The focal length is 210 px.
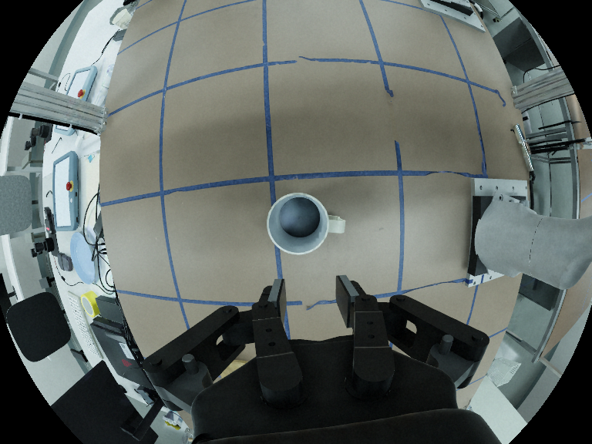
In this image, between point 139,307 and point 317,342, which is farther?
point 139,307

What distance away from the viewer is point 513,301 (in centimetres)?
37.6

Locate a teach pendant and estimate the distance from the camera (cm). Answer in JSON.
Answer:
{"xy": [66, 201], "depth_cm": 44.8}

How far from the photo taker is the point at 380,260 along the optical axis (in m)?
0.378

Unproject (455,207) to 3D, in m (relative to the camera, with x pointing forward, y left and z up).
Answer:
(0.357, -0.337, 0.030)

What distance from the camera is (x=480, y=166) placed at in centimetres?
34.1

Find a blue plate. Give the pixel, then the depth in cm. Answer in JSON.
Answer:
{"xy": [79, 253], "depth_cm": 50.9}

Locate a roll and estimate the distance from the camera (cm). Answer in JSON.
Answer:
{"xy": [90, 297], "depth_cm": 49.7}

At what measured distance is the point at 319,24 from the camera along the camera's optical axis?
320 mm

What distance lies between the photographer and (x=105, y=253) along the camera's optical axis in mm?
441

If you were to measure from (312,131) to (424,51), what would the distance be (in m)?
0.360

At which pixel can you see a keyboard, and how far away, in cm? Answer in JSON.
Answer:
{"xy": [92, 347], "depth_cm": 56.4}

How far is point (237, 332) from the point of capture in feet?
0.311

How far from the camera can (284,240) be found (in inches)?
12.62

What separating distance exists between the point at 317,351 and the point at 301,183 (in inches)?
12.63

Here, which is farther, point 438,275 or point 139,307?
point 139,307

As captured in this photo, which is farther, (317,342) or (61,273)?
(61,273)

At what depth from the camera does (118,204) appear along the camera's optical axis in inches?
15.40

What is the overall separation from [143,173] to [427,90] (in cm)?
64.4

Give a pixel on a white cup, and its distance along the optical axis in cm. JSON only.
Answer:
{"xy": [305, 223], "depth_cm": 36.7}

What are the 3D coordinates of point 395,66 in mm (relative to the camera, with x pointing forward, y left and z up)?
(326, -208, 326)

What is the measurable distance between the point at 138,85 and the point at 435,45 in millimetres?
746
